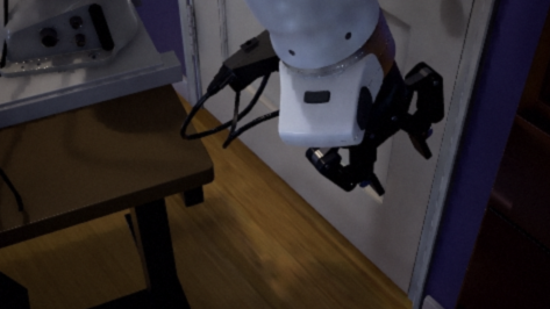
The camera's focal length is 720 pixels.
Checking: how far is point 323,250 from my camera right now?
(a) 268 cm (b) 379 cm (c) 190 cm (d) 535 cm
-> (c)
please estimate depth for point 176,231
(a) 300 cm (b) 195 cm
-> (b)
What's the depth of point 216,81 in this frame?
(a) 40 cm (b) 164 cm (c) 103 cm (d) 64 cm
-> (d)
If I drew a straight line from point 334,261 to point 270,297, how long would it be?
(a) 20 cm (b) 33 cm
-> (a)
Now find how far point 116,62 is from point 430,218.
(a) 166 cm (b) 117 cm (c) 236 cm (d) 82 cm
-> (d)
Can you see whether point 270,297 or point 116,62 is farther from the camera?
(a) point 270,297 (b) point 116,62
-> (a)
